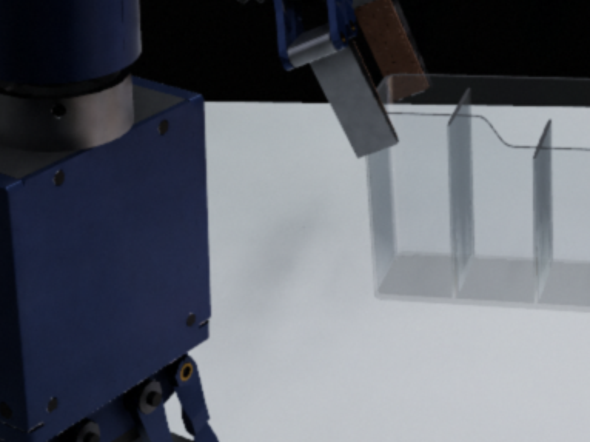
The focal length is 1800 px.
Q: i need the depth for the spot at pixel [210, 431]
Report lengths in inches. Format: JSON
A: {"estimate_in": 22.8}
Q: depth from camera for the spot at pixel [134, 147]
Report lengths in inches. Format: JSON
A: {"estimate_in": 19.8}
Q: What distance separates the spot at pixel [31, 370] from the camera? Report lengths in inches. Format: JSON
A: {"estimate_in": 19.3}
Q: How far from the camera would you say the spot at pixel [88, 48] is? Report lengths in inches. Format: JSON
A: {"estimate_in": 18.6}
